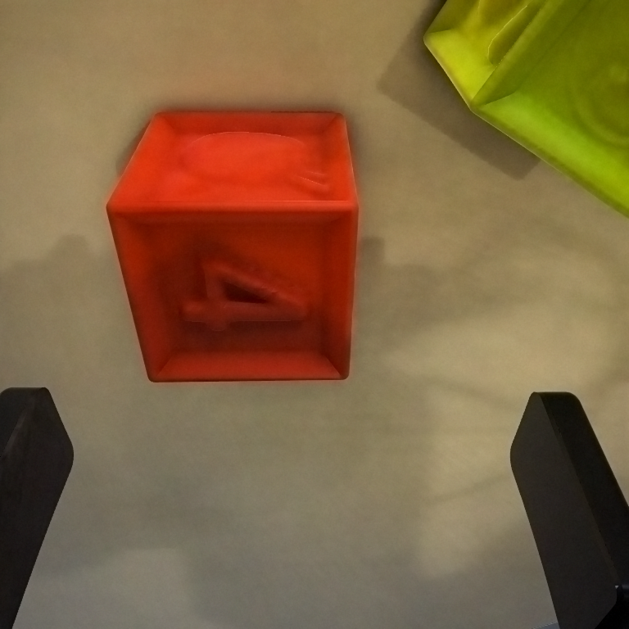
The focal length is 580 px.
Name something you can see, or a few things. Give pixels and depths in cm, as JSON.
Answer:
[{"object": "red cube", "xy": [264, 214], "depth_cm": 12.4}]

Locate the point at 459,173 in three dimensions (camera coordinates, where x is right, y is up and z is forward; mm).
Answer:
(45, 44, 179)

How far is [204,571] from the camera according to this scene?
332mm

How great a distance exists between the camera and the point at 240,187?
13.7cm

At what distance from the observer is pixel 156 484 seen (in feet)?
0.912

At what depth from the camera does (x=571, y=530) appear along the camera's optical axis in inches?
3.46

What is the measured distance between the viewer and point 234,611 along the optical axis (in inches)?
14.39

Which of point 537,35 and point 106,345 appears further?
point 106,345

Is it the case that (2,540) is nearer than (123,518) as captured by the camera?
Yes

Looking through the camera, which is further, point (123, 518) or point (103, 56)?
point (123, 518)

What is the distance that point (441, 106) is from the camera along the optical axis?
0.166 metres

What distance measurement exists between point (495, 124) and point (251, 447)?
0.189m

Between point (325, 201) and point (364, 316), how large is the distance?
0.315 ft

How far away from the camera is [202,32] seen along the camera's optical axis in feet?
0.499

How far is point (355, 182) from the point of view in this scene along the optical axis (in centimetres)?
18.0

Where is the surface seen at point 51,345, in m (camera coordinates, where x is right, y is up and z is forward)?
(-0.101, -0.012, 0.220)

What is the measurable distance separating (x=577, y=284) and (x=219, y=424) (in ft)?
0.509

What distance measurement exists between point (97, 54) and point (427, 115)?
9.3 centimetres
